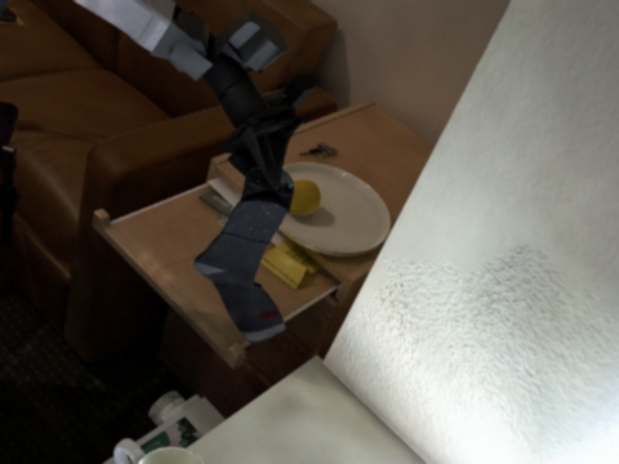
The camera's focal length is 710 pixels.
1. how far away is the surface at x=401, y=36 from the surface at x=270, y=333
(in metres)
0.96 m
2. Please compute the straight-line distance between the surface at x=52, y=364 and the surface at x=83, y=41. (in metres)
1.00 m
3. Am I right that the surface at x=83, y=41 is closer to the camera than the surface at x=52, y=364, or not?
no
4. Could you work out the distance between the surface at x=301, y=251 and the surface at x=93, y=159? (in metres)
0.46 m
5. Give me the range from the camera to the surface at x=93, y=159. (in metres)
1.42 m
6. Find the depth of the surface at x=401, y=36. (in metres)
1.73 m
